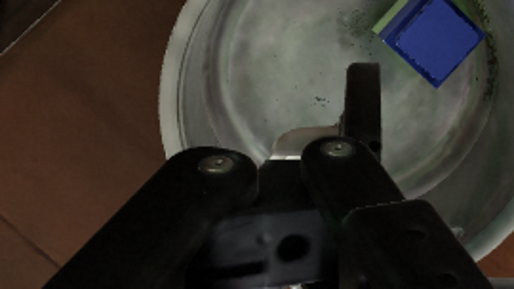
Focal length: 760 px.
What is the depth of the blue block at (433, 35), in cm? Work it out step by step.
Physical size ≈ 3.4 cm
Opposite edges: (403, 7), (462, 61)
Size in the image = sqrt((462 - 403)^2 + (61 - 7)^2) = 80 px
Depth = focal length * physical size / size in the image = 760 * 3.4 / 80 = 32.3 cm
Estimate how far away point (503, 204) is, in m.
0.304
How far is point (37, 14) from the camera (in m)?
1.067
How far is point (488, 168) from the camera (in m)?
0.335
